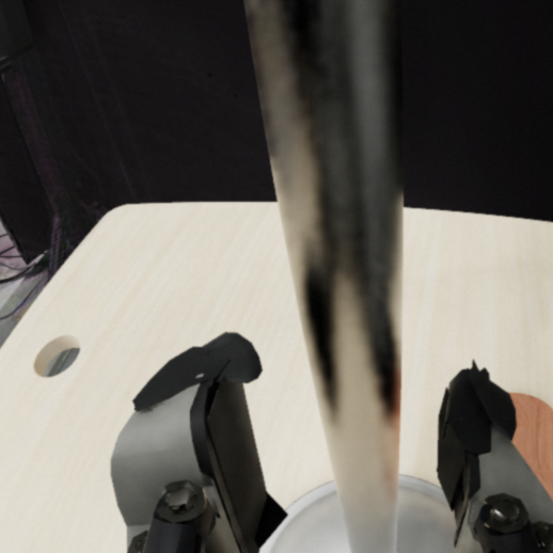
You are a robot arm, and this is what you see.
Is the camera closer to pixel column 218, row 218 than to pixel column 421, row 478?
(1) Yes
(2) No
(2) No
pixel column 391, row 248 or pixel column 347, row 516 nearer to camera
(1) pixel column 347, row 516
(2) pixel column 391, row 248
(2) pixel column 391, row 248
What depth would a depth sensor at the camera report for pixel column 46, row 327?
(1) 47.0 centimetres
(2) 72.8 centimetres
(1) 47.0 centimetres
At what distance from the camera does pixel column 433, row 535 appear?
(1) 75.0 centimetres
(2) 23.8 centimetres
(3) 133.0 centimetres
(4) 42.3 centimetres
(2) 23.8 centimetres
